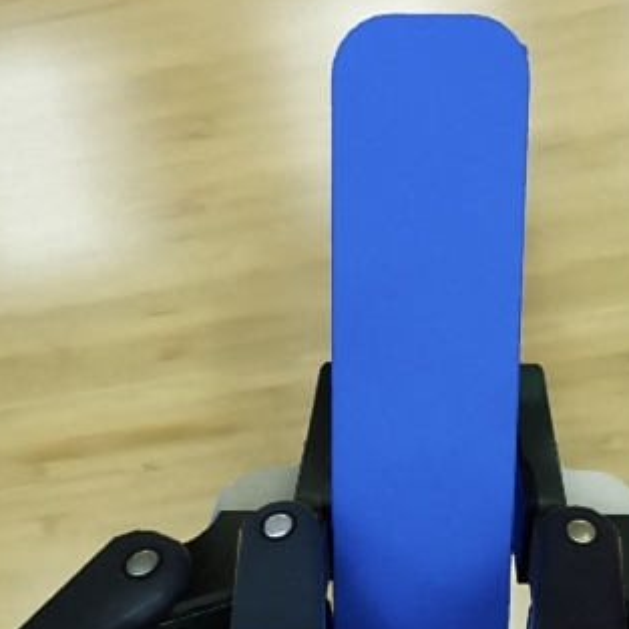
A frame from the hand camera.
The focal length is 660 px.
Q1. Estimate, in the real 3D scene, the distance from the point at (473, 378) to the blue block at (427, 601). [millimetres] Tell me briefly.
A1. My estimate is 37 millimetres.

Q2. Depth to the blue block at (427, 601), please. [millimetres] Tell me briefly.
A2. I'd estimate 102 millimetres.

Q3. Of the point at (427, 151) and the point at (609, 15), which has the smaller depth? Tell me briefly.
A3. The point at (427, 151) is closer.

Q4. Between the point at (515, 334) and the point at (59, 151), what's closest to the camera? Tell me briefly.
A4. Closer: the point at (515, 334)

